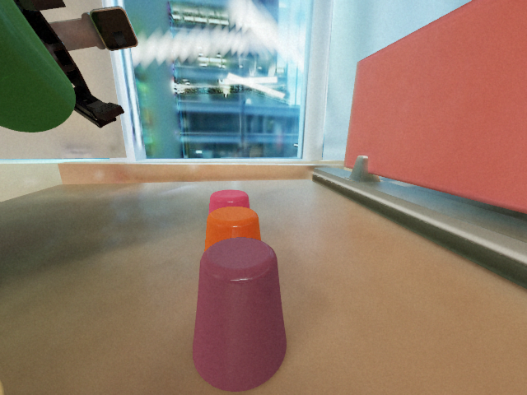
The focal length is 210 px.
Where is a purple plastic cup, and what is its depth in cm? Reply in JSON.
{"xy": [230, 305], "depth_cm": 13.7}
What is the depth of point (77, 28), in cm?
26.8
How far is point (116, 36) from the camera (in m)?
0.297
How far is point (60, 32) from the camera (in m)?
0.264
